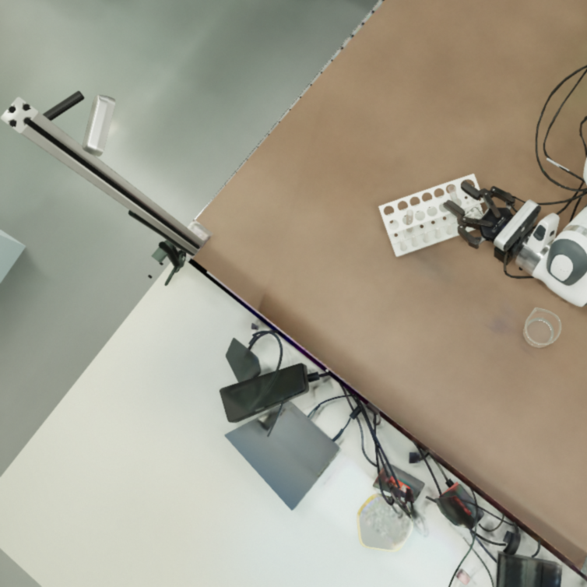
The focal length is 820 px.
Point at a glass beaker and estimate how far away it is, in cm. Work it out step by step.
Location: (541, 332)
Edges: (527, 319), (556, 338)
Apparent size = √((556 − 527)² + (338 − 319)²) = 35 px
Physical size ≈ 7.5 cm
Depth = focal length × physical size ÷ apparent size = 820 × 7.5 ÷ 35 = 175.7 cm
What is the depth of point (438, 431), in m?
1.824
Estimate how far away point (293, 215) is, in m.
1.936
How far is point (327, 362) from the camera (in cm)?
186.3
